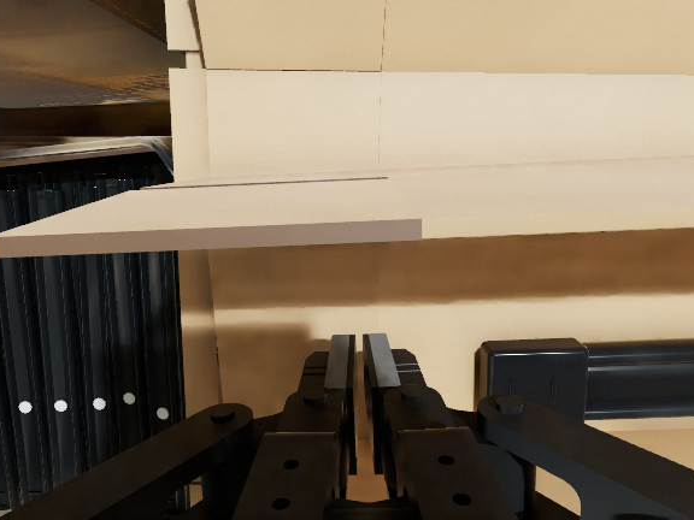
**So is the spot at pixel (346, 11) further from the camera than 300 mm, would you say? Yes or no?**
No.

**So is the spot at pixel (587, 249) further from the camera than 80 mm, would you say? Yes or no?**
Yes.

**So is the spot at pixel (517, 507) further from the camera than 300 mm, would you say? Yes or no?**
No.

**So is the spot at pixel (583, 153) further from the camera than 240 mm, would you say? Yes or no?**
No.

